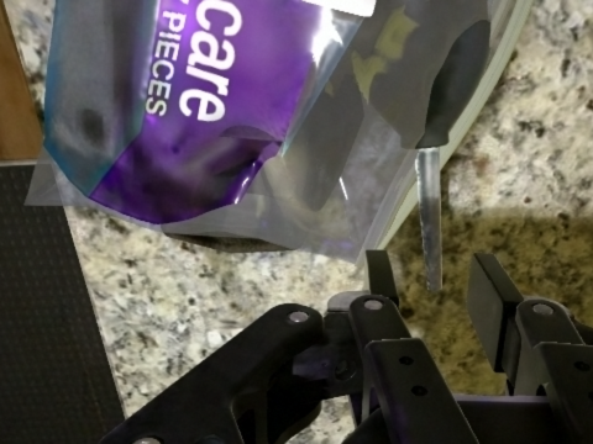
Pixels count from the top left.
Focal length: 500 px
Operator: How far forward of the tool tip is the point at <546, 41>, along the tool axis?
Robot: approximately 70 mm
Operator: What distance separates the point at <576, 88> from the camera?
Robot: approximately 220 mm
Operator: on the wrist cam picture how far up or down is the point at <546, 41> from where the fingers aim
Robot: up by 76 mm
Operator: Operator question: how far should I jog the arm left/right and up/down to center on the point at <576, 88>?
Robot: right by 73 mm, then up by 57 mm
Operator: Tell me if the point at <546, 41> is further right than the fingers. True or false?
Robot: true
